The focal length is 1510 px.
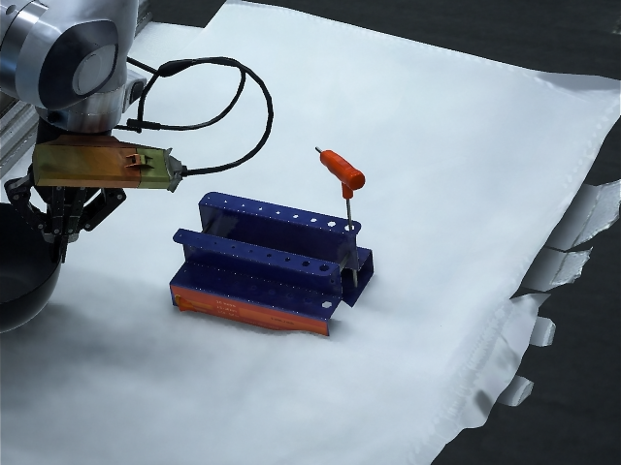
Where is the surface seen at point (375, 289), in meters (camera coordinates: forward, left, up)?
(1.653, -0.071, -0.062)

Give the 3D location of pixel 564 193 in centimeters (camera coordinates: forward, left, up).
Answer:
(173.7, -29.2, 4.5)

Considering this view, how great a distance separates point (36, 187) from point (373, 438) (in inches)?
17.18

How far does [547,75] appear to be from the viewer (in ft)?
6.41

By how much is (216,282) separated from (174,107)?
0.41 m

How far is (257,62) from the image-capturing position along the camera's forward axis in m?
2.05

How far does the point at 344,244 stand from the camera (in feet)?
5.29

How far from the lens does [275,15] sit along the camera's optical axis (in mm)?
2133

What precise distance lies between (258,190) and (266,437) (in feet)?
1.36

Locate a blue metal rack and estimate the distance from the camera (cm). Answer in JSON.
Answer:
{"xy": [271, 291], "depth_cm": 166.4}

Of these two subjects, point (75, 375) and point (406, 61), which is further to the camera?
point (406, 61)

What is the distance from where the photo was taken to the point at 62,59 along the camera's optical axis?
1368mm

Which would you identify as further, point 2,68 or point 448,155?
point 448,155

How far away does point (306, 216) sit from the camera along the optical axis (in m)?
1.63

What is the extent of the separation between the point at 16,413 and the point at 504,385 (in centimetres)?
49.9

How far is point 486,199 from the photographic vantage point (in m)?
1.75

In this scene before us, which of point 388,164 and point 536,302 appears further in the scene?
point 388,164

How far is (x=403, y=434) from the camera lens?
4.678 feet
